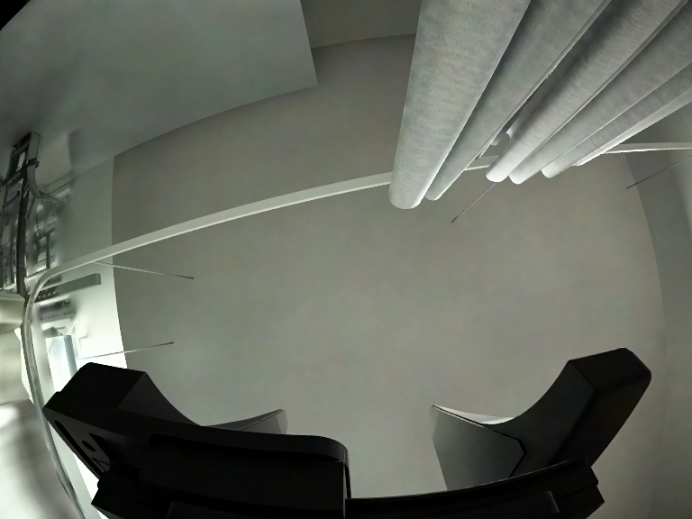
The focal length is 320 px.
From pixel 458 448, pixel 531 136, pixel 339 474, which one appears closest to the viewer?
pixel 339 474

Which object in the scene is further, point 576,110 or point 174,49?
point 174,49

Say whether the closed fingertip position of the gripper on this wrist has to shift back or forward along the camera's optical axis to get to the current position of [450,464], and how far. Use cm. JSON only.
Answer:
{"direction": "back", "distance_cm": 4.0}

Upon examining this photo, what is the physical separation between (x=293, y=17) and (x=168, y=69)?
0.77m

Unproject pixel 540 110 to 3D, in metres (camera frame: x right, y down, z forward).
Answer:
(0.391, -0.300, 0.504)

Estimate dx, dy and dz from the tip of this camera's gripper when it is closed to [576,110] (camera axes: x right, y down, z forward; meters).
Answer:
(0.424, -0.359, 0.286)

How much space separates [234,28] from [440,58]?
4.912ft

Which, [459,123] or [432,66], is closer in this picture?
[432,66]

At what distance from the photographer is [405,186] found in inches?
28.83

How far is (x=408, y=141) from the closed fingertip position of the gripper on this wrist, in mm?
514

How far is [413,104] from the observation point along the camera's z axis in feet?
1.48

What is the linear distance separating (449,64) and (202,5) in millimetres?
1445

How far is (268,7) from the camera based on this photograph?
3.894 feet

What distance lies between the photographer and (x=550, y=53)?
0.811ft

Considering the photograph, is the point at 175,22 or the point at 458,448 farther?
the point at 175,22

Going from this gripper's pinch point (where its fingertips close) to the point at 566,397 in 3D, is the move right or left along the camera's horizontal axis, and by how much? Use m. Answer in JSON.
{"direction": "right", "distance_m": 0.038}

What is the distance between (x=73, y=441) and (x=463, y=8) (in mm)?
410

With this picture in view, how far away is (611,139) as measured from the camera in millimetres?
549

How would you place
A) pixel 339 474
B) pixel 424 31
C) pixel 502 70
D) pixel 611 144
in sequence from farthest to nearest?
1. pixel 611 144
2. pixel 502 70
3. pixel 424 31
4. pixel 339 474

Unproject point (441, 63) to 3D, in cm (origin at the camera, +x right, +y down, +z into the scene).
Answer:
(12.3, -25.2, 34.0)

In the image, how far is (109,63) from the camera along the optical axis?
3.745ft

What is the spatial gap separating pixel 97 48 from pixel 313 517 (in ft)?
6.41

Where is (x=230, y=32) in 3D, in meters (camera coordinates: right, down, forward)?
(-0.607, -1.189, 1.284)

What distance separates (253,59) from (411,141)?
152.8 cm

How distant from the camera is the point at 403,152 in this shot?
60.1 centimetres

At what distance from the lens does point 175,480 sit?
0.03 meters

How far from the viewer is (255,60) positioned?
1.55m
